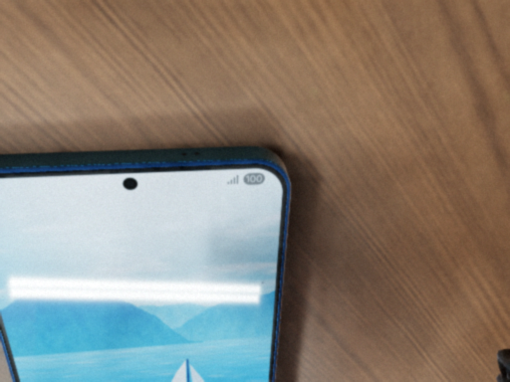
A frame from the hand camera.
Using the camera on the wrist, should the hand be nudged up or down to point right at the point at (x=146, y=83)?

up

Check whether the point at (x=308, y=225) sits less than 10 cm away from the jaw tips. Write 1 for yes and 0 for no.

1

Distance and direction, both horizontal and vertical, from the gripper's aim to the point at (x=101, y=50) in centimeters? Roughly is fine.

left 3 cm, up 4 cm

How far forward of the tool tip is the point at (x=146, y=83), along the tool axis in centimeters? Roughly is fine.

6 cm

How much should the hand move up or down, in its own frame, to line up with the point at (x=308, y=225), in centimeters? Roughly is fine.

down 1 cm

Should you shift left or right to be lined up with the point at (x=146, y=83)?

left

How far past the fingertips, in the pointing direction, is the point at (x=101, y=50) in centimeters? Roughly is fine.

5 cm

